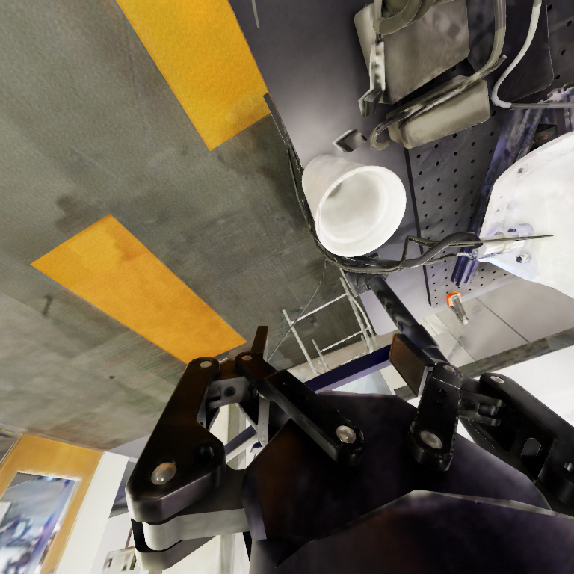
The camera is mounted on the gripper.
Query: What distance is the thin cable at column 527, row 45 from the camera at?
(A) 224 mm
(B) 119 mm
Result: (A)
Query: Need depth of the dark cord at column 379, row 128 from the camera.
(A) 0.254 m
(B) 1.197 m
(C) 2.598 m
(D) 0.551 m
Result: (A)
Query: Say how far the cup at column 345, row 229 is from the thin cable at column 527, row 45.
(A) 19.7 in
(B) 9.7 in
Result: (B)
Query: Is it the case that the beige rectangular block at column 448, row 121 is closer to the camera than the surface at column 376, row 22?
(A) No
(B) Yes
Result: (A)
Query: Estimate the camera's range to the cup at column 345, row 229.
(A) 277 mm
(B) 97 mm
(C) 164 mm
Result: (A)
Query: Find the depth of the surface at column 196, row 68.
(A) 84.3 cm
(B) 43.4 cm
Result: (A)
